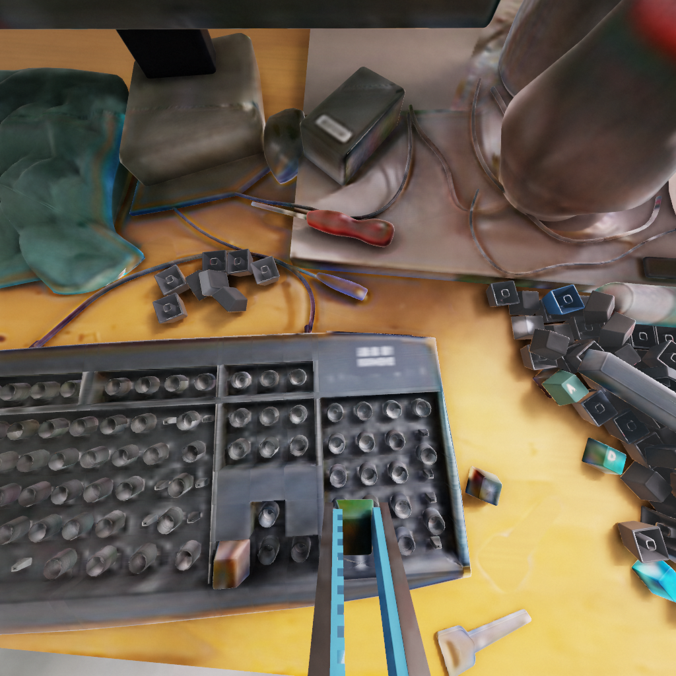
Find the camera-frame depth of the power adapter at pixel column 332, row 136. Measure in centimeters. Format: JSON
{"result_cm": 14.9}
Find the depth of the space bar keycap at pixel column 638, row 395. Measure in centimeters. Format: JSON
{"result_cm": 12.8}
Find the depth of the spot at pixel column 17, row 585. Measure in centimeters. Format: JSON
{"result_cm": 12.3}
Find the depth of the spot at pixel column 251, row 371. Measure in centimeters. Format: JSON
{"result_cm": 14.8}
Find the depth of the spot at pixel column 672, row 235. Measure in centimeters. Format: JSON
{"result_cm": 16.7}
